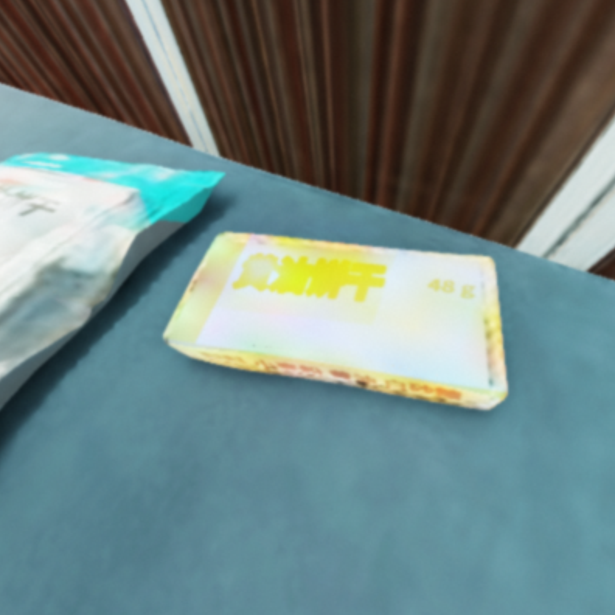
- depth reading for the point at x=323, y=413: 12.0 cm.
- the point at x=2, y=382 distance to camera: 14.0 cm.
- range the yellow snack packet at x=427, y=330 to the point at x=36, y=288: 18.2 cm.
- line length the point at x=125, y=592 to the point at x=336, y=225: 19.7 cm.
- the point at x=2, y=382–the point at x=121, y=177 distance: 12.8 cm.
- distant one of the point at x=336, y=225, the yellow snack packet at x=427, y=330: The point at x=336, y=225.
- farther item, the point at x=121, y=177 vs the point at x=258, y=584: The point at x=121, y=177.
